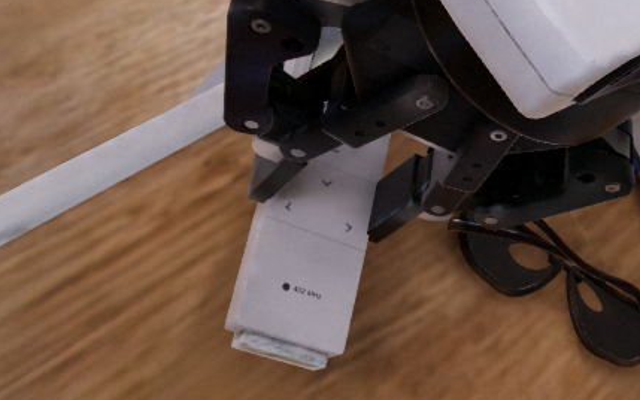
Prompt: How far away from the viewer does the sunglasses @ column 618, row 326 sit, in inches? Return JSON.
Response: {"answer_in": 17.7}

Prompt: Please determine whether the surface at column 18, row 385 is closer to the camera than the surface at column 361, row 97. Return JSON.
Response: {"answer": false}

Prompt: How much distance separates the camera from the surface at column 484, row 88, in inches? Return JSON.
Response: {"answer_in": 8.4}

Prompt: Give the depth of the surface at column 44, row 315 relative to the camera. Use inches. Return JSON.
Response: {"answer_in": 13.5}

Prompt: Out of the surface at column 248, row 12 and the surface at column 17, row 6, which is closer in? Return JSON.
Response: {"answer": "surface at column 248, row 12"}

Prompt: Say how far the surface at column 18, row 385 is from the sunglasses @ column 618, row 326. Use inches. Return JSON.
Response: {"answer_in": 11.0}

